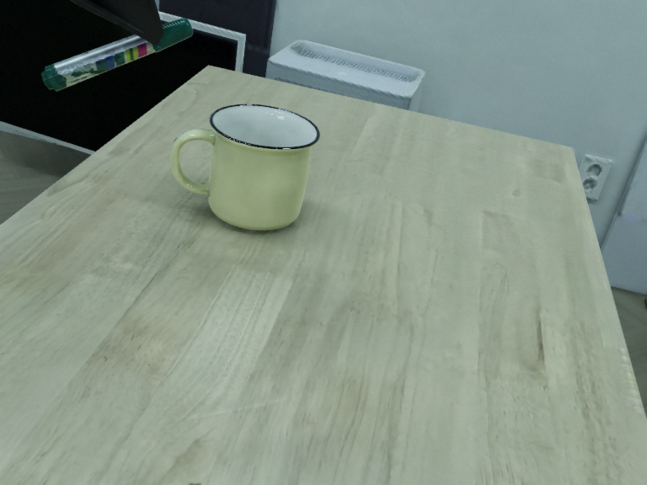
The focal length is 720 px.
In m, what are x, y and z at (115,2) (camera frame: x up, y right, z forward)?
(0.174, -0.150, 0.522)

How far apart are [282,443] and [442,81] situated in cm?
163.7

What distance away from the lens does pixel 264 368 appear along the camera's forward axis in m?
0.484

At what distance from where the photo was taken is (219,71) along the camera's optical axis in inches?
39.01

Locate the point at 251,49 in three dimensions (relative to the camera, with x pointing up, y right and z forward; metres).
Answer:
(0.534, -0.199, 1.989)

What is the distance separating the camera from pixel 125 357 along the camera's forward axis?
472mm

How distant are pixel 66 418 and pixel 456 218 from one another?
1.424 ft

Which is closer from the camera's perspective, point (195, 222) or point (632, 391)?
point (632, 391)

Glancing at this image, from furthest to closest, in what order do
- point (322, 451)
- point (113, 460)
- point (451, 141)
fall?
point (451, 141) → point (322, 451) → point (113, 460)

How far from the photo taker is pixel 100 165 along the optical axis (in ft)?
2.288

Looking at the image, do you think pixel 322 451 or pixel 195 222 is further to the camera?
pixel 195 222

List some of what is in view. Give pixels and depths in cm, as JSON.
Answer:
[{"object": "marker pen", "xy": [120, 51], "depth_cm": 54.7}, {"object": "mug", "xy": [240, 167], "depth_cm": 60.1}]

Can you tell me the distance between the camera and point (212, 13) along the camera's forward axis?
1965 mm

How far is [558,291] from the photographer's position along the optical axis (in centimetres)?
63.3

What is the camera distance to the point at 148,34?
542 millimetres

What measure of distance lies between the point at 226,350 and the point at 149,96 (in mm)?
1423

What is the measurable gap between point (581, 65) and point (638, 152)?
28.8cm

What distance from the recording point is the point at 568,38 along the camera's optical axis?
1.813m
